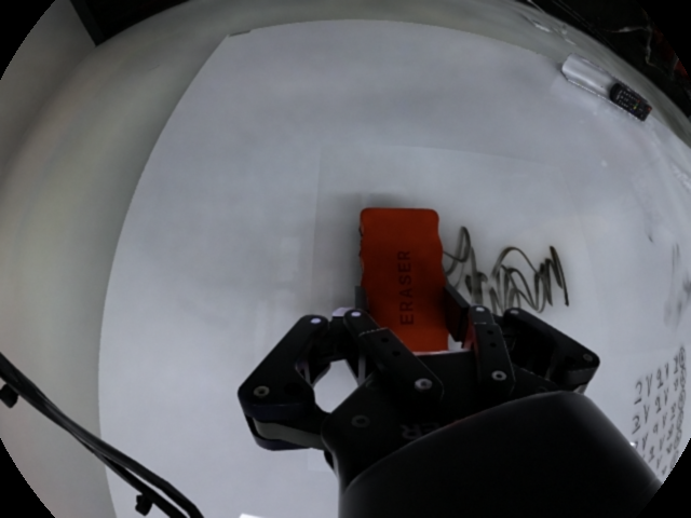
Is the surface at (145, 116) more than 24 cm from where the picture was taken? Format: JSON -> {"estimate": true}
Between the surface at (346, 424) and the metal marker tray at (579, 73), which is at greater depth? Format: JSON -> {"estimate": "metal marker tray at (579, 73)"}
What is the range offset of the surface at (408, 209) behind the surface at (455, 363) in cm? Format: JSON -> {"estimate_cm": 9.0}
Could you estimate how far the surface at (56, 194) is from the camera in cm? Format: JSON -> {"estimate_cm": 27.2}
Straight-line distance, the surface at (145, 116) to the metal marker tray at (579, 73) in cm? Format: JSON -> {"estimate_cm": 82.6}
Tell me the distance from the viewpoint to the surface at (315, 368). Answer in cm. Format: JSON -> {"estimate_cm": 11.8}
